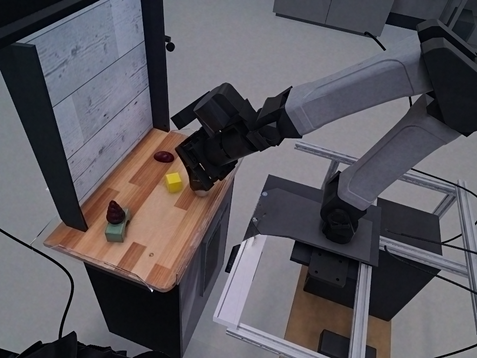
[request] Depth comparison between the dark red egg and the dark red ridged cone: which is farther?
[reply] The dark red egg is the more distant one.
[request] how far the green arch block at (113, 234) from the yellow block at (175, 182)
[reply] They're about 16.6 centimetres apart.
[request] At what distance from the camera does the yellow block at (175, 182) appear?
[reply] About 72.3 centimetres from the camera.
